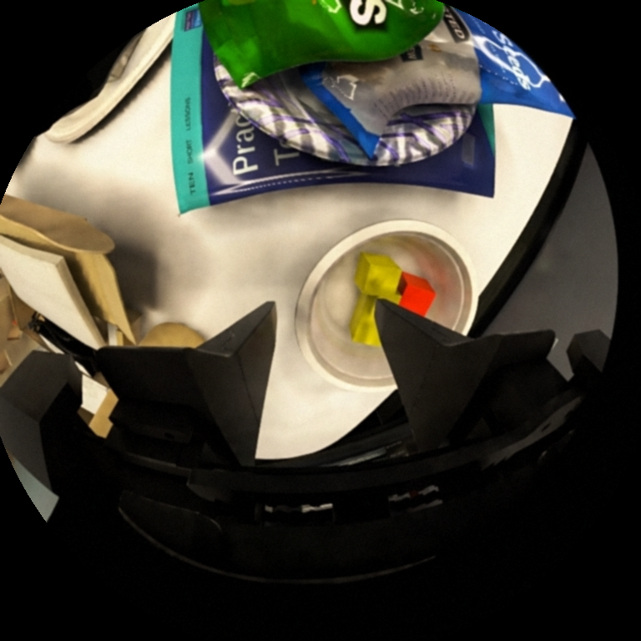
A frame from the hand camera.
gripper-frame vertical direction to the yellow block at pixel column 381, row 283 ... down
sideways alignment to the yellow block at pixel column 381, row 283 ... 5.1 centimetres to the right
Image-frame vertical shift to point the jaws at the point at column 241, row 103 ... up
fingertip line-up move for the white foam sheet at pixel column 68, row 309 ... 21.9 centimetres to the left, then 0.2 centimetres up
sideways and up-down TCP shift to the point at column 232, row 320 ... 8.6 centimetres to the left, then 6.2 centimetres down
